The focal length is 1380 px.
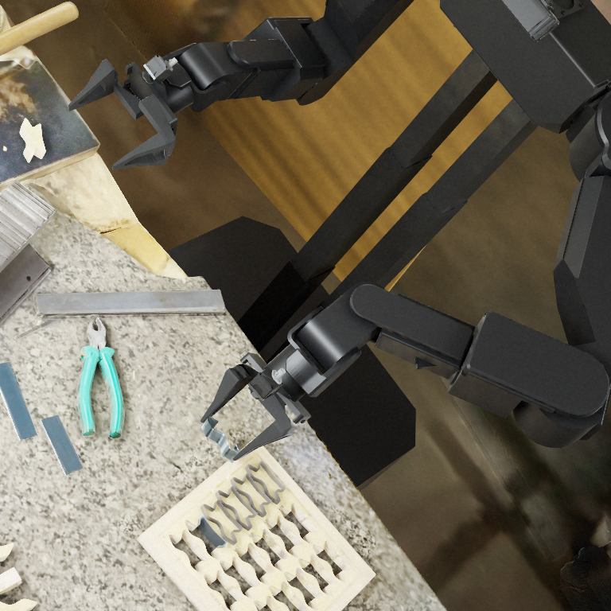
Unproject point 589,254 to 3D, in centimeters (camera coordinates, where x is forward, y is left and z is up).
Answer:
(169.1, -34.7, 6.3)

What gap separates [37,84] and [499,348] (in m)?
0.742

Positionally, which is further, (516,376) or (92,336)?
(92,336)

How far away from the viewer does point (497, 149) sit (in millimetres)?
2046

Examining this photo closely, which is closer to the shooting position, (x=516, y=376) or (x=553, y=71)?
(x=516, y=376)

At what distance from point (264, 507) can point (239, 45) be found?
64.5 centimetres

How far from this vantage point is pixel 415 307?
1638 millimetres

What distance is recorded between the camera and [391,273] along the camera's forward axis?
2.340 metres

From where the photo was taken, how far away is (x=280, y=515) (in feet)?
5.593

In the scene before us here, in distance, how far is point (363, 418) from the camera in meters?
2.802

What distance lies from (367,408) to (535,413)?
1205 millimetres

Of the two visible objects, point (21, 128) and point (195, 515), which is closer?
point (195, 515)

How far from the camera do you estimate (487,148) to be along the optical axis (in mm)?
2058

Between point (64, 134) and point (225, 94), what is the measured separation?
22.9 cm

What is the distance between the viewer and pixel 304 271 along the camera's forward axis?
7.996 ft

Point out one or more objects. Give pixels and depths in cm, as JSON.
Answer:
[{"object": "long blue metal strip", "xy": [16, 414], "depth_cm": 162.7}, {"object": "short blue metal strip", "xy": [71, 465], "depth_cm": 162.6}, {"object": "hammer", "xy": [59, 13], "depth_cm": 194.0}, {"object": "small bent metal strip", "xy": [212, 423], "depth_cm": 168.4}, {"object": "flat steel bar", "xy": [64, 302], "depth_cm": 172.7}, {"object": "wooden board", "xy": [268, 493], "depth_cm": 170.3}]

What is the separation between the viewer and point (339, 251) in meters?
2.403

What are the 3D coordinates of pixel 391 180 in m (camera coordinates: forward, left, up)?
(2.213, -0.137, 0.200)
